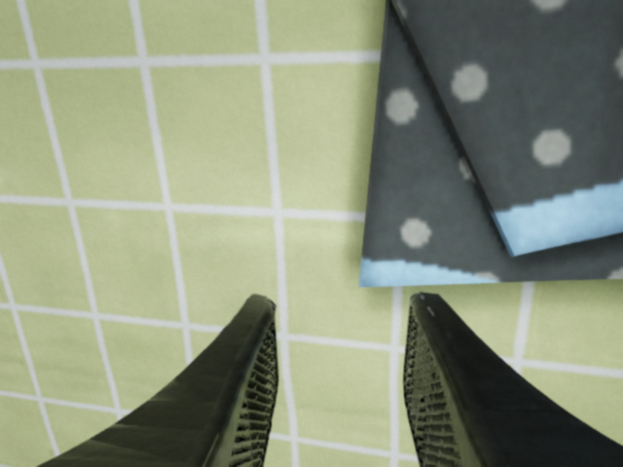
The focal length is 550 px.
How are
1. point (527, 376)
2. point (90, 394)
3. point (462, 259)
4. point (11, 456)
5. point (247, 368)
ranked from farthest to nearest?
point (11, 456) > point (90, 394) > point (527, 376) > point (462, 259) > point (247, 368)

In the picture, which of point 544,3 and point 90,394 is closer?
point 544,3

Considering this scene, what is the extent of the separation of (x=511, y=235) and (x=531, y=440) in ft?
0.286

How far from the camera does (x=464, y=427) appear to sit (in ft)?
0.237

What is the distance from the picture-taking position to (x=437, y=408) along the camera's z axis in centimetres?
9.2

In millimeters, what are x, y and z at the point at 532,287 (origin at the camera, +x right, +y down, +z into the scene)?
(66, 16, 165)

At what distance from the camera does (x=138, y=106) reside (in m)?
0.175

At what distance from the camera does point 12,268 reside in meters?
0.217

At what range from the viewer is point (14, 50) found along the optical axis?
0.584ft

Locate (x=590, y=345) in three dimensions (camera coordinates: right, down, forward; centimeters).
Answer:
(8.5, 3.4, 16.8)

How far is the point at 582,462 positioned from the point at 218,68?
0.453 ft

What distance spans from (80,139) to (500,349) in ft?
0.505

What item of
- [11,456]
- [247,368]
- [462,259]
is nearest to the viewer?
[247,368]

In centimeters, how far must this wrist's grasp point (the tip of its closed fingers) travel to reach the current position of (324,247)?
5.9

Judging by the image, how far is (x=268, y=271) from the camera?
187mm

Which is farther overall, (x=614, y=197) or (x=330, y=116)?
(x=330, y=116)

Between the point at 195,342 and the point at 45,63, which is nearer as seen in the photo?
the point at 45,63

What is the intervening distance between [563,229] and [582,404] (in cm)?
6.9

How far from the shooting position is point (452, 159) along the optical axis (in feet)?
0.480

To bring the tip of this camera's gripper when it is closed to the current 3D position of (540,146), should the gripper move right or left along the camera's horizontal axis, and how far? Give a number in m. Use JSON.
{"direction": "right", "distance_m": 0.049}

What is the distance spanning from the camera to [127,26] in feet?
0.541

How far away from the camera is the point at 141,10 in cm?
16.2

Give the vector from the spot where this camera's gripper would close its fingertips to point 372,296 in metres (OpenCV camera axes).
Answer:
(0.012, 0.000, 0.060)

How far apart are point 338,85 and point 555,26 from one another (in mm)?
57

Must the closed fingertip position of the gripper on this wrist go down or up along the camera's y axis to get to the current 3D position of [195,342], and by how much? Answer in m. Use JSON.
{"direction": "down", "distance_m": 0.021}

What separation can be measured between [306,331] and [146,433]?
12.6 cm

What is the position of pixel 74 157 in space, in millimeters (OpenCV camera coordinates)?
(-81, -26, 189)
